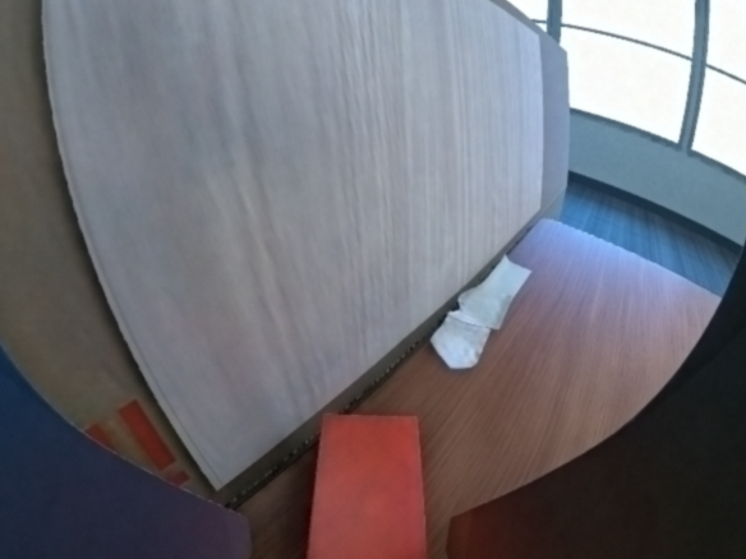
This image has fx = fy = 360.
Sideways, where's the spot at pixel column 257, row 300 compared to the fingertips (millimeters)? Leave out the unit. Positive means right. -22
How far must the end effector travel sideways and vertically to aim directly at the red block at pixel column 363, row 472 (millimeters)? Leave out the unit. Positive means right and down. (+4, -12)
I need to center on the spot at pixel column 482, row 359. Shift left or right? right
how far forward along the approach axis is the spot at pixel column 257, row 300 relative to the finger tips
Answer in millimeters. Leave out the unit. 10
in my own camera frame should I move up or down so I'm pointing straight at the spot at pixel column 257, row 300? up
